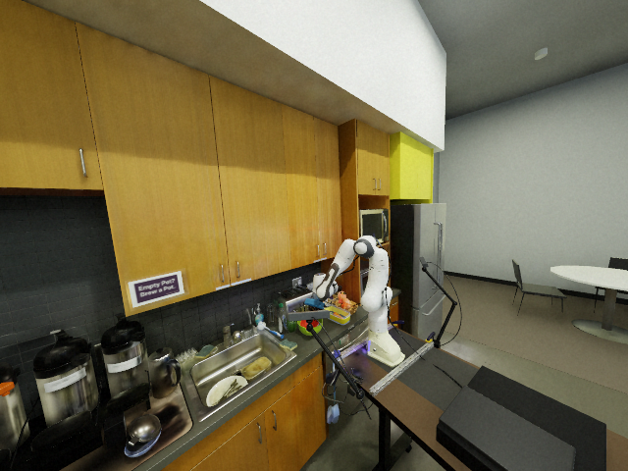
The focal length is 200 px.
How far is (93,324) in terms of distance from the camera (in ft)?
3.32

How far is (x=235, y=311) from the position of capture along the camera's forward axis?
59.71 inches

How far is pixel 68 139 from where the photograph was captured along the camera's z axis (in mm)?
739

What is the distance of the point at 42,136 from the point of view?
0.70 meters

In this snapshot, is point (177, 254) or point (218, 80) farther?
point (218, 80)

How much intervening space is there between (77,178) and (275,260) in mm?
979

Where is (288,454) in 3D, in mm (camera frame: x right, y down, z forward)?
(-151, 1327, 1195)

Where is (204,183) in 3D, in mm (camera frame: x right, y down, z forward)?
(-586, -281, 1058)

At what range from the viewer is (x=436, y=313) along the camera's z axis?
250.3 centimetres

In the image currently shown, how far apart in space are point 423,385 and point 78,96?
6.273 ft

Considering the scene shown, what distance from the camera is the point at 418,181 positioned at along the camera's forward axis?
235.8 cm

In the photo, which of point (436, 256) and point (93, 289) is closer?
point (93, 289)

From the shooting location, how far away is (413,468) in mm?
1328

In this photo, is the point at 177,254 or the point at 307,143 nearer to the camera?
the point at 177,254

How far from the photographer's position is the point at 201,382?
48.04 inches

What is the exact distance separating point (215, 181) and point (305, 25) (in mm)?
924

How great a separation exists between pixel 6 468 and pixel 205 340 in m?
0.77
